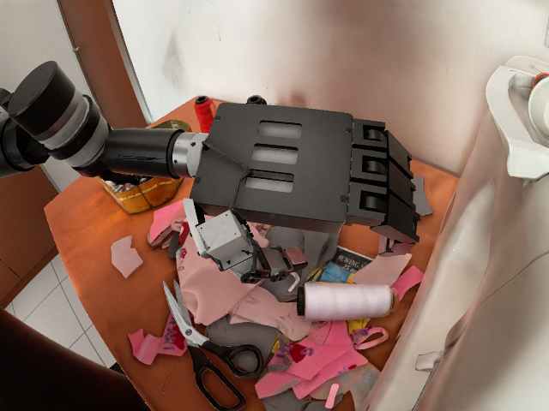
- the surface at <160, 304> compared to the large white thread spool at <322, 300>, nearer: The large white thread spool at <322, 300>
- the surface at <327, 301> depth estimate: 29 cm
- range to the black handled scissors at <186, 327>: 32 cm
